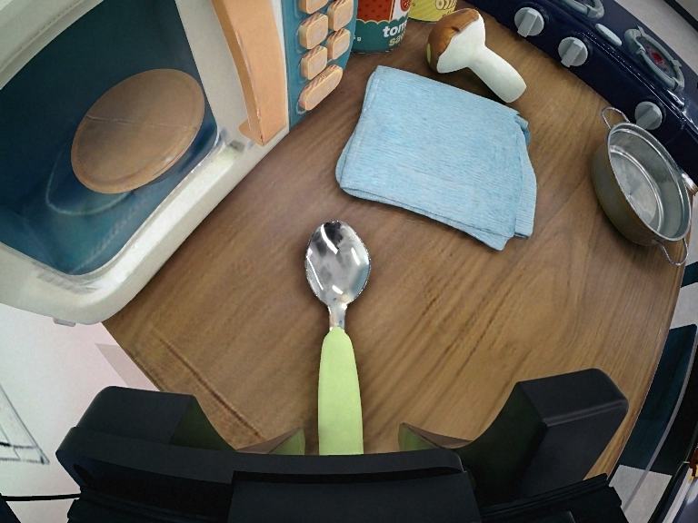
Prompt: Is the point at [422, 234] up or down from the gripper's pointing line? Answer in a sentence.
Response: For pointing at the point at [422, 234], the required vertical shift in gripper coordinates is up.

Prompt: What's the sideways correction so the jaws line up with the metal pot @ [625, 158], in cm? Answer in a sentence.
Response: The left/right displacement of the metal pot @ [625, 158] relative to the tool tip is 24 centimeters right.

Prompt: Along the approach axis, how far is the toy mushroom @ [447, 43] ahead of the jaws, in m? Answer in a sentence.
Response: The forward distance from the fingertips along the gripper's pointing direction to the toy mushroom @ [447, 43] is 0.14 meters.

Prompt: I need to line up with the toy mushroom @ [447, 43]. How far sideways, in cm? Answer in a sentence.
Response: Relative to the jaws, the side-to-side position of the toy mushroom @ [447, 43] is 7 centimeters right.

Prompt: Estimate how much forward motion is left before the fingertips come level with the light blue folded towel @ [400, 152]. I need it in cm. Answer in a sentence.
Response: The axial distance from the jaws to the light blue folded towel @ [400, 152] is 11 centimeters.

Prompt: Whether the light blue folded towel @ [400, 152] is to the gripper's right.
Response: Yes

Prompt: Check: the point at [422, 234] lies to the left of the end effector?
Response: No

